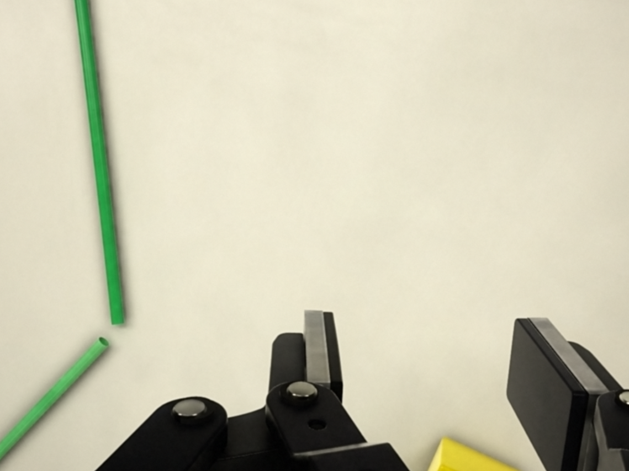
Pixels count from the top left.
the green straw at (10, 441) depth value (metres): 0.464
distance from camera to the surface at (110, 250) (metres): 0.445
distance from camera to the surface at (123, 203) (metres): 0.451
